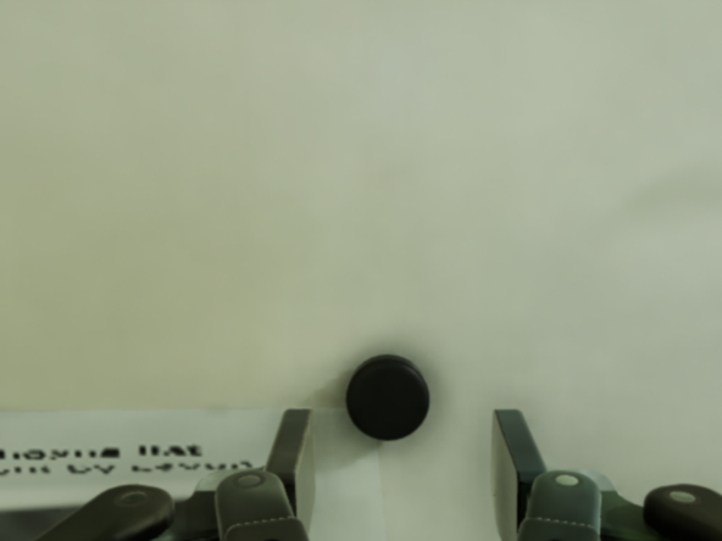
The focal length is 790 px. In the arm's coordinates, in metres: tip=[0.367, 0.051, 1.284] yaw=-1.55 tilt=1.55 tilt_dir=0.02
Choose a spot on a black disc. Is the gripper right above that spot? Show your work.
Black disc: at (386, 408)
Spot straight below the gripper: below the picture
Error right in the picture ≈ -0.004 m
Error up in the picture ≈ 0.013 m
Picture right, in the arm's axes = (cos(yaw), sin(yaw)) = (cos(-1.55), sin(-1.55)) = (0.021, -1.000)
Picture up, in the arm's axes = (-sin(yaw), cos(yaw)) = (1.000, 0.021)
Move = error right × picture right + error up × picture up = -0.004 × (0.021, -1.000) + 0.013 × (1.000, 0.021) = (0.013, 0.004) m
Goal = tip + move = (0.367, 0.051) + (0.013, 0.004) = (0.380, 0.055) m
Distance to move = √(0.013² + 0.004²) = 0.014 m
Lined up (within 0.02 m)? 0.014 < 0.02, so yes
